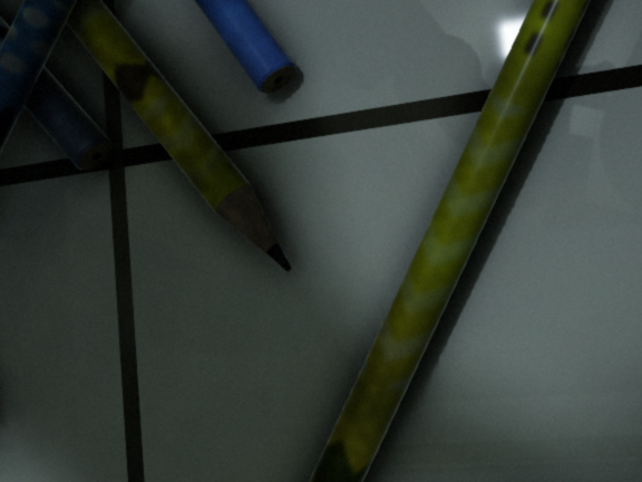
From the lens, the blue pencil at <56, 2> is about 0.14 meters away.
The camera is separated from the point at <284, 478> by 0.14 meters.
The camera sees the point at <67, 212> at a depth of 0.16 meters.
